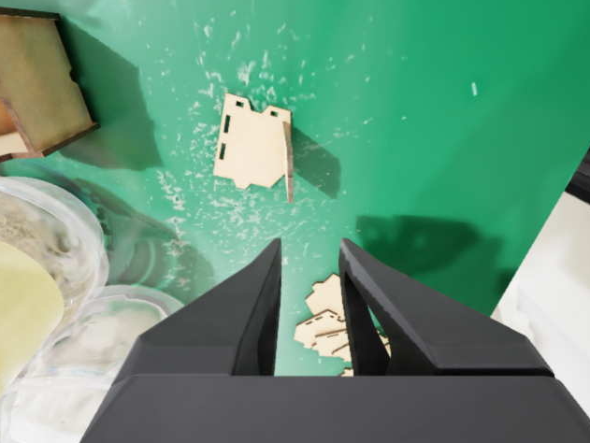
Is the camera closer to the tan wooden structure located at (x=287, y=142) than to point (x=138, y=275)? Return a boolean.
True

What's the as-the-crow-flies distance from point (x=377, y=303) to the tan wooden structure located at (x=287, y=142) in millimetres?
Approximately 102 mm

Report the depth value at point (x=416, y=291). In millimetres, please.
Approximately 69 mm

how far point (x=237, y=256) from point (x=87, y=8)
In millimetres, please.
Approximately 181 mm

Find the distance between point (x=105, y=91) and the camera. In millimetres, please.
Approximately 176 mm

